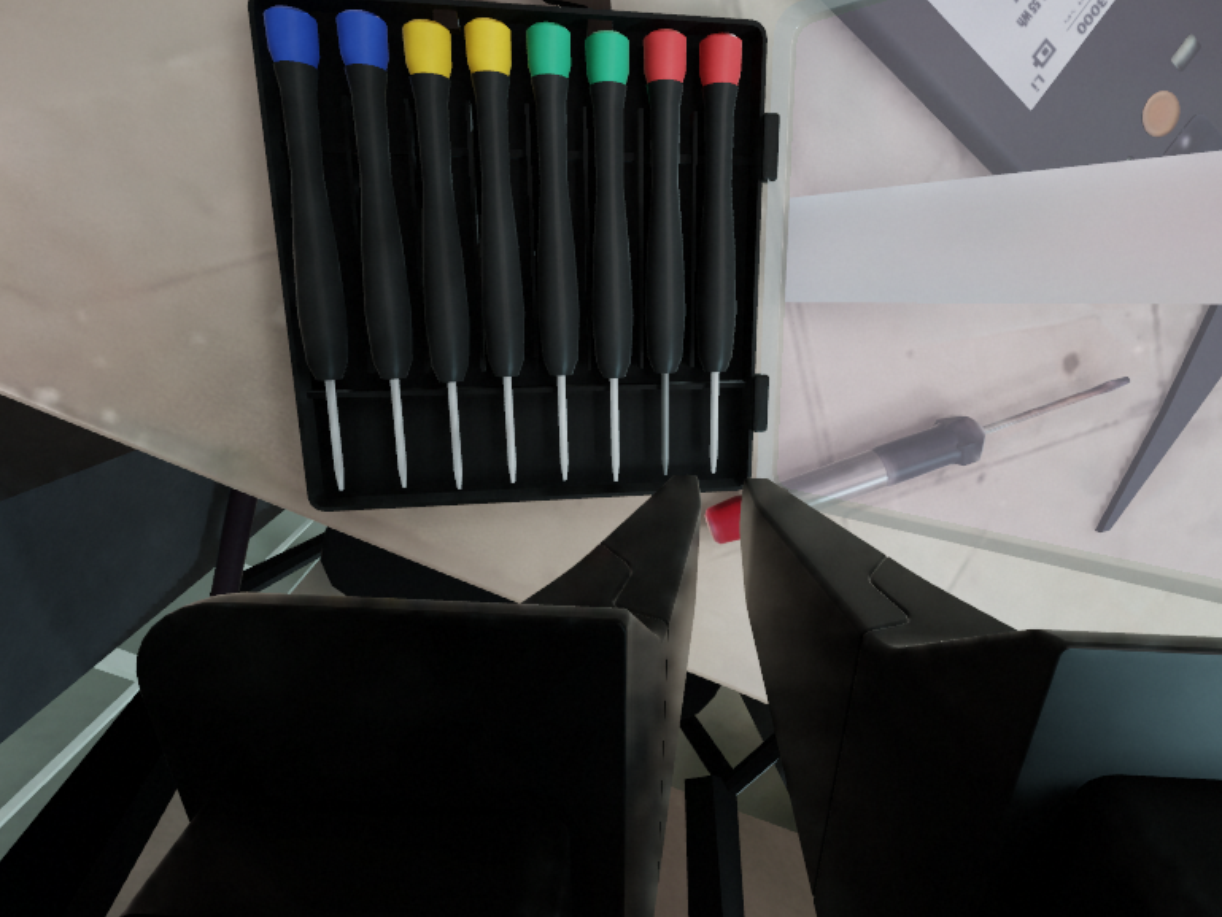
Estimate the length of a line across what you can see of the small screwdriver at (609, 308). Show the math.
Actual span ≈ 10.7 cm
Opposite edges: (606, 30), (612, 468)
Span in the image = sqrt((612 - 606)^2 + (468 - 30)^2) = 438 px
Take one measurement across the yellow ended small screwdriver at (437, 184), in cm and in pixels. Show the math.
Actual span ≈ 10.8 cm
Opposite edges: (425, 19), (461, 481)
Span in the image = sqrt((461 - 425)^2 + (481 - 19)^2) = 463 px
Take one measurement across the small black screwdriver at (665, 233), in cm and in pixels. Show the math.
Actual span ≈ 11.0 cm
Opposite edges: (665, 29), (665, 474)
Span in the image = 474 - 29 = 445 px
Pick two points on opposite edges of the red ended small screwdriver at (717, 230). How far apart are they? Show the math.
Actual span ≈ 10.9 cm
Opposite edges: (715, 466), (720, 33)
Span in the image = sqrt((720 - 715)^2 + (466 - 33)^2) = 433 px
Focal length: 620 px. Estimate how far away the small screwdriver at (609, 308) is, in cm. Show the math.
Distance = focal length * actual span / span in the image = 620 * 10.7 / 438 = 15.1 cm
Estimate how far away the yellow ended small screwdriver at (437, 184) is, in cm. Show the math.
Distance = focal length * actual span / span in the image = 620 * 10.8 / 463 = 14.5 cm
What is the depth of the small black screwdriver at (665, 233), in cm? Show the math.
Distance = focal length * actual span / span in the image = 620 * 11.0 / 445 = 15.3 cm
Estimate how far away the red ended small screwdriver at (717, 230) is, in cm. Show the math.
Distance = focal length * actual span / span in the image = 620 * 10.9 / 433 = 15.6 cm
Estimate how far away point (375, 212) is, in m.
0.146
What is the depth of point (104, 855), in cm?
26.0
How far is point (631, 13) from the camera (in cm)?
14.7
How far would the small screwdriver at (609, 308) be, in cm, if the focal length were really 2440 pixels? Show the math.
Distance = focal length * actual span / span in the image = 2440 * 10.7 / 438 = 59.6 cm
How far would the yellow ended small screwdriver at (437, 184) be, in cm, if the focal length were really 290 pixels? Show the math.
Distance = focal length * actual span / span in the image = 290 * 10.8 / 463 = 6.8 cm
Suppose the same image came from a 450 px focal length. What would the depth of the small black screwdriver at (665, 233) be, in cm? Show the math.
Distance = focal length * actual span / span in the image = 450 * 11.0 / 445 = 11.1 cm
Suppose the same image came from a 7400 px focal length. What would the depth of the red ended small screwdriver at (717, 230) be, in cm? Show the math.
Distance = focal length * actual span / span in the image = 7400 * 10.9 / 433 = 186.3 cm
